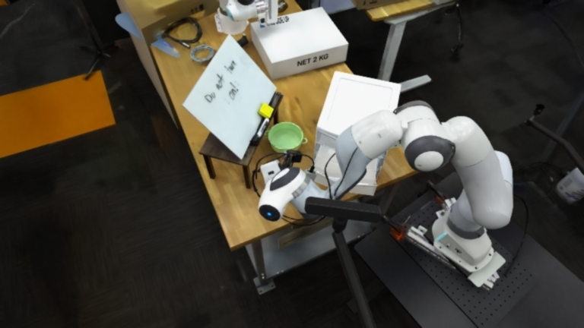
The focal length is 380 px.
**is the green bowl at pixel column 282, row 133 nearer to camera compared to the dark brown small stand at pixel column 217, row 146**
no

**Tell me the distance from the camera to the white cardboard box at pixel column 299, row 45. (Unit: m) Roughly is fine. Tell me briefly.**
Estimated at 1.9 m.

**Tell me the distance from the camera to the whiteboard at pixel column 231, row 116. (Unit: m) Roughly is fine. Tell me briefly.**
Depth: 1.4 m.

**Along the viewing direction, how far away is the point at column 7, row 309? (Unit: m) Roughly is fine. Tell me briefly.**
Roughly 2.0 m.

